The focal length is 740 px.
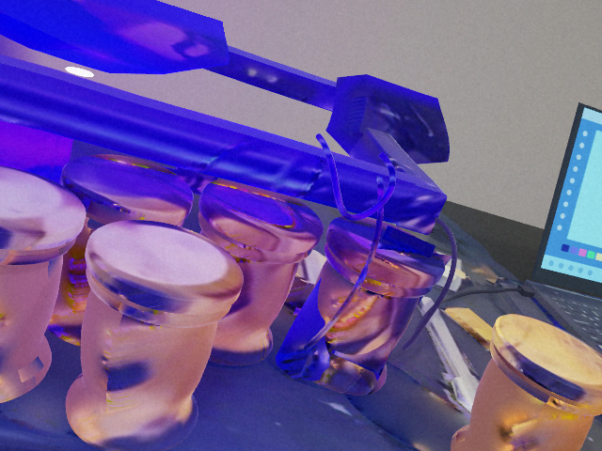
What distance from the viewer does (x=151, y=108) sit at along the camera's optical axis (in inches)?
19.62

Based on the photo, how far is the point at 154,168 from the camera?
0.536 metres

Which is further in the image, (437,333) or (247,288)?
(437,333)

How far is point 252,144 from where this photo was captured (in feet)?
1.710

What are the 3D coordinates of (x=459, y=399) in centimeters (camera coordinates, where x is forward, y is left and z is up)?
(60.4, -13.0, -14.3)

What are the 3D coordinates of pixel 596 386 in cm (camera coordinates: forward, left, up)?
(47.5, -19.1, -10.4)

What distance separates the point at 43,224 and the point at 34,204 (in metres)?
0.024

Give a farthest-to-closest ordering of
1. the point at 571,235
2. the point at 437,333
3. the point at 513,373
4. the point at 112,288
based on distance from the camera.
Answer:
1. the point at 571,235
2. the point at 437,333
3. the point at 513,373
4. the point at 112,288

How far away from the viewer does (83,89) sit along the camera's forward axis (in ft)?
1.581

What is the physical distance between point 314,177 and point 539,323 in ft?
0.649

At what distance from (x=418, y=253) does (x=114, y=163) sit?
0.233 meters

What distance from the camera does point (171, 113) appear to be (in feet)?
1.655

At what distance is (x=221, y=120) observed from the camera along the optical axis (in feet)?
1.745

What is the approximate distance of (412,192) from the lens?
559 millimetres

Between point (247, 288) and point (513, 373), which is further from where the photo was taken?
point (247, 288)

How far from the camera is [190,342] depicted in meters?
0.411

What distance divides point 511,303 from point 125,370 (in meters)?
0.548
